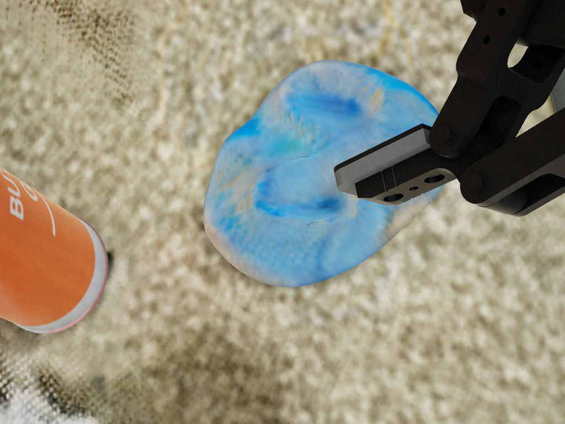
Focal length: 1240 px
> Which would the camera see as farther away: the spot at 485,24 or the spot at 48,252? Answer in a sentence.
The spot at 48,252 sits farther back.
> How distant is the spot at 528,195 from the spot at 382,153? A rough figure will do. Tell me briefly.
Best guess: 5 cm.
> Along the optical axis, what's the offset from the spot at 506,80 to the spot at 282,138? A rough figure will do. Tell me briefly.
Something like 26 cm.
> Roughly how far is the spot at 48,252 from the spot at 485,24 in the actual scene? A rough figure will do. Tell me briefly.
Around 29 cm, point to point.
> How far from the camera would you say the spot at 382,153 is? A rough figure will do. Answer in a sentence.
I'd say 38 cm.
> the spot at 528,195 or the spot at 248,210 nearer to camera
Answer in a sentence.
It's the spot at 528,195.
